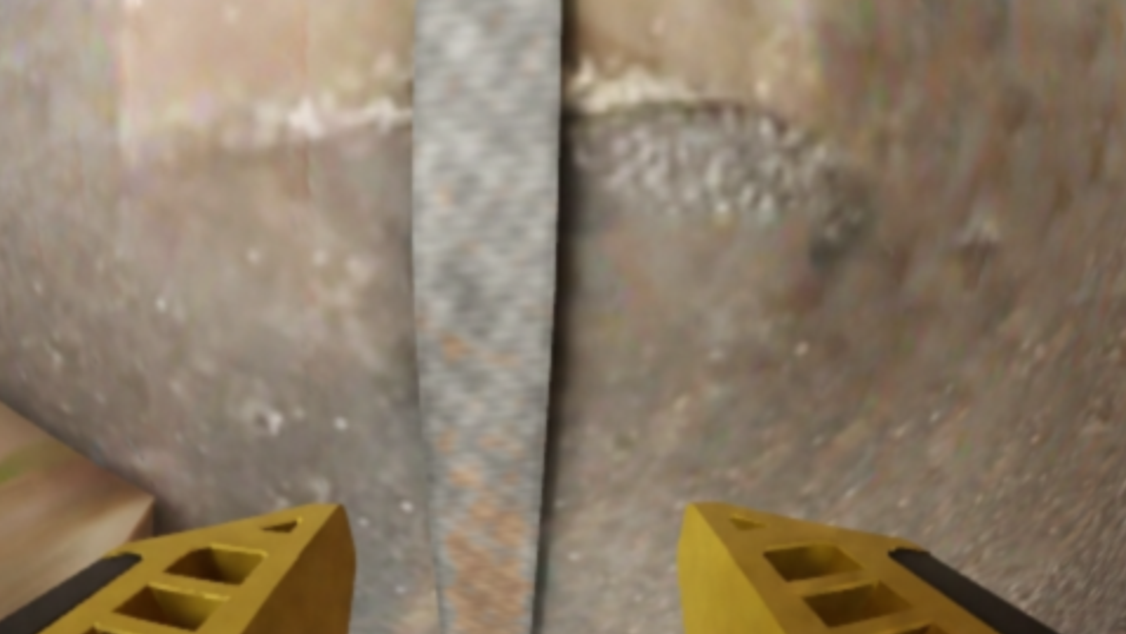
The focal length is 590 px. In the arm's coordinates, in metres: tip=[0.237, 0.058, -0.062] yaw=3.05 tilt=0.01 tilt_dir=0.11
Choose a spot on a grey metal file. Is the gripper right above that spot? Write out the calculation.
Grey metal file: at (481, 265)
Where the gripper would land: (518, 425)
Error right in the image ~ -0.006 m
Error up in the image ~ 0.034 m
Image right, in the arm's axes = (cos(yaw), sin(yaw)) = (cos(3.05), sin(3.05)) = (-0.996, 0.091)
Image up, in the arm's axes = (-sin(yaw), cos(yaw)) = (-0.091, -0.996)
Move = error right * image right + error up * image up = -0.006 * (-0.996, 0.091) + 0.034 * (-0.091, -0.996) = (0.003, -0.034) m
Goal = tip + move = (0.237, 0.058) + (0.003, -0.034) = (0.240, 0.024) m
Length of the move = sqrt(0.003**2 + (-0.034)**2) = 0.034 m
Lined up (within 0.02 m)? 0.034 >= 0.02, so no
